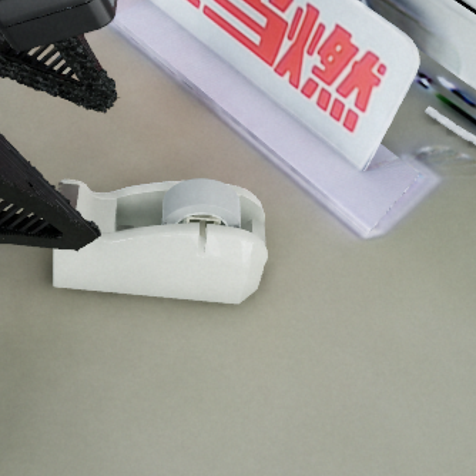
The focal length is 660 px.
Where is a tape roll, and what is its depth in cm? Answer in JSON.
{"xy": [188, 190], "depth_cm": 35.0}
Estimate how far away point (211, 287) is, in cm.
37.4
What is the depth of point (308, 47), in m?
0.443
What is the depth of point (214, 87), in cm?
48.8
